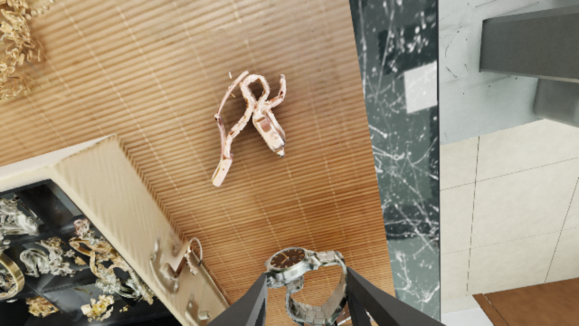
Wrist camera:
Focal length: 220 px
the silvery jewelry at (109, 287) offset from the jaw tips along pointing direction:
0.7 cm
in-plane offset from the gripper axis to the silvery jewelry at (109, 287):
left by 13.5 cm / down by 1.4 cm
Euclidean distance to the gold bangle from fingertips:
19.4 cm
